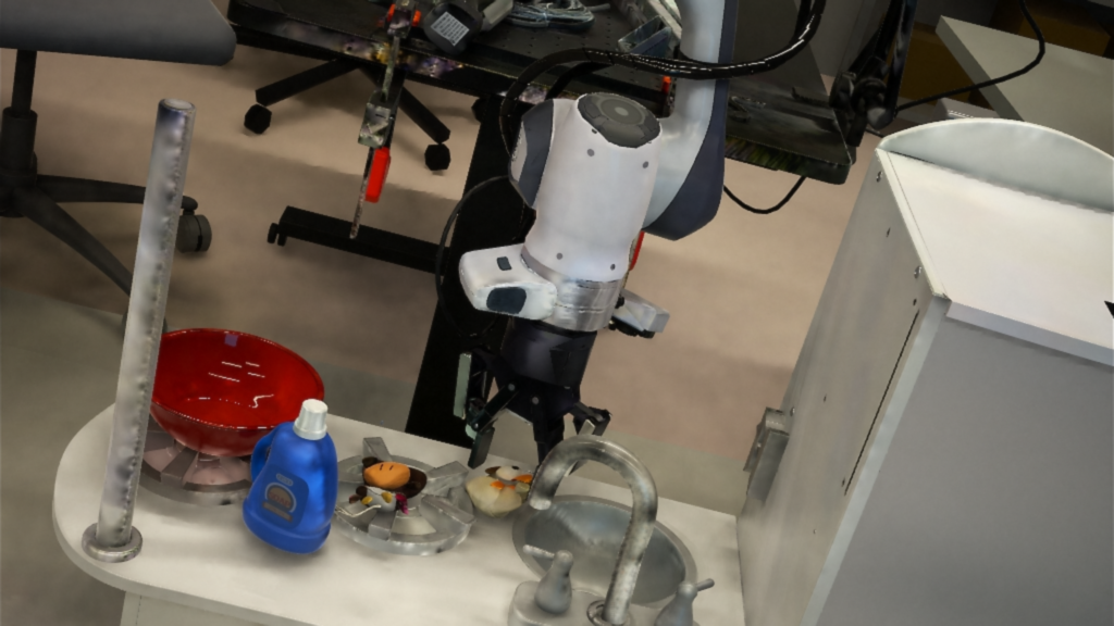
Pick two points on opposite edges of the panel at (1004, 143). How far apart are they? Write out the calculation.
Physical size: about 5.2 cm
Edge pixels: (994, 180), (1011, 119)
Size in the image = sqrt((1011 - 994)^2 + (180 - 119)^2) = 63 px
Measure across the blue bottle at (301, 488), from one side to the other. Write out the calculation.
Physical size: about 6.9 cm
Edge pixels: (252, 479), (337, 495)
Size in the image = sqrt((337 - 252)^2 + (495 - 479)^2) = 86 px
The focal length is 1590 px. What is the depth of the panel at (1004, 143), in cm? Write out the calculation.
Distance from the camera = focal length * physical size / size in the image = 1590 * 5.2 / 63 = 131.2 cm
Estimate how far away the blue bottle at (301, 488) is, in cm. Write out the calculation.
Distance from the camera = focal length * physical size / size in the image = 1590 * 6.9 / 86 = 127.6 cm
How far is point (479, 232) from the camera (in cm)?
163.0
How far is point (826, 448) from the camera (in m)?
1.219
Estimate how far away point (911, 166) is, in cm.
128.8
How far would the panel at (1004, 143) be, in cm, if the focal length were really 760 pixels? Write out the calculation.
Distance from the camera = focal length * physical size / size in the image = 760 * 5.2 / 63 = 62.7 cm
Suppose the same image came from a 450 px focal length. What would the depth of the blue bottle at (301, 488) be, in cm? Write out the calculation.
Distance from the camera = focal length * physical size / size in the image = 450 * 6.9 / 86 = 36.1 cm
